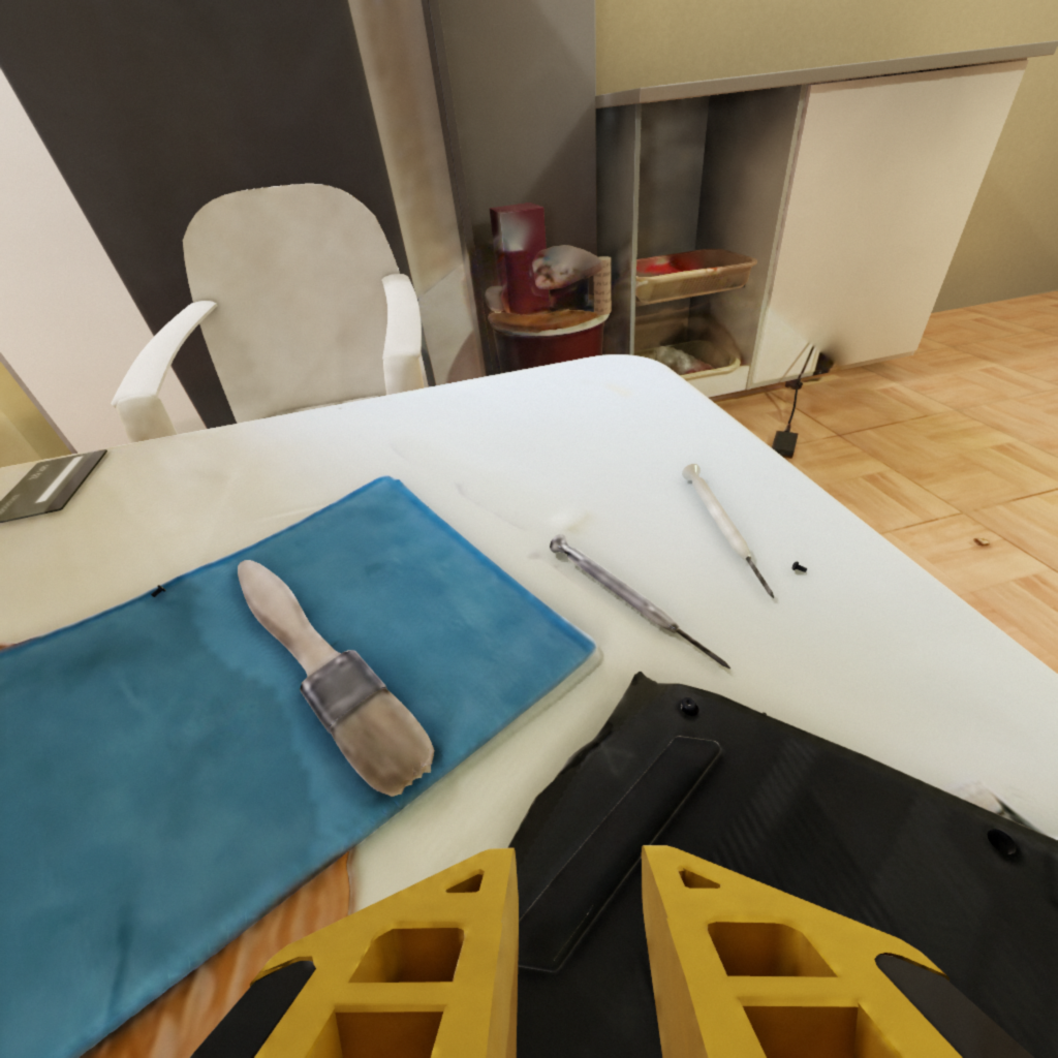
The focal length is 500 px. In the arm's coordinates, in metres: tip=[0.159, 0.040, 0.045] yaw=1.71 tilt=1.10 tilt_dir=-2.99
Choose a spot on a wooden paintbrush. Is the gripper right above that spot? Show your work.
Wooden paintbrush: at (378, 717)
Where the gripper would land: (585, 949)
Offset right in the image ≈ -0.070 m
Offset up in the image ≈ 0.068 m
Image right, in the arm's axes = (cos(yaw), sin(yaw)) = (cos(1.71), sin(1.71)) = (-0.139, 0.990)
Image up, in the arm's axes = (-sin(yaw), cos(yaw)) = (-0.990, -0.139)
Move = offset right × image right + offset up × image up = -0.070 × (-0.139, 0.990) + 0.068 × (-0.990, -0.139) = (-0.058, -0.079) m
Goal = tip + move = (0.159, 0.040) + (-0.058, -0.079) = (0.101, -0.039) m
Length of the move = √((-0.058)² + (-0.079)²) = 0.098 m
Lined up (within 0.02 m)? 0.098 ≥ 0.02, so no
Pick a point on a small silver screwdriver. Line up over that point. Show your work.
Small silver screwdriver: at (701, 487)
Where the gripper would land: (585, 949)
Offset right in the image ≈ 0.082 m
Offset up in the image ≈ 0.208 m
Image right, in the arm's axes = (cos(yaw), sin(yaw)) = (cos(1.71), sin(1.71)) = (-0.139, 0.990)
Image up, in the arm's axes = (-sin(yaw), cos(yaw)) = (-0.990, -0.139)
Move = offset right × image right + offset up × image up = 0.082 × (-0.139, 0.990) + 0.208 × (-0.990, -0.139) = (-0.217, 0.052) m
Goal = tip + move = (0.159, 0.040) + (-0.217, 0.052) = (-0.058, 0.092) m
Length of the move = √((-0.217)² + 0.052²) = 0.223 m
Lined up before the move (within 0.02 m)? 0.223 ≥ 0.02, so no
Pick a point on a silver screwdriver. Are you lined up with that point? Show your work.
Silver screwdriver: at (556, 545)
Where the gripper would land: (585, 949)
Offset right in the image ≈ -0.002 m
Offset up in the image ≈ 0.165 m
Image right, in the arm's axes = (cos(yaw), sin(yaw)) = (cos(1.71), sin(1.71)) = (-0.139, 0.990)
Image up, in the arm's axes = (-sin(yaw), cos(yaw)) = (-0.990, -0.139)
Move = offset right × image right + offset up × image up = -0.002 × (-0.139, 0.990) + 0.165 × (-0.990, -0.139) = (-0.163, -0.025) m
Goal = tip + move = (0.159, 0.040) + (-0.163, -0.025) = (-0.004, 0.015) m
Length of the move = √((-0.163)² + (-0.025)²) = 0.165 m
Lined up (within 0.02 m)? 0.165 ≥ 0.02, so no
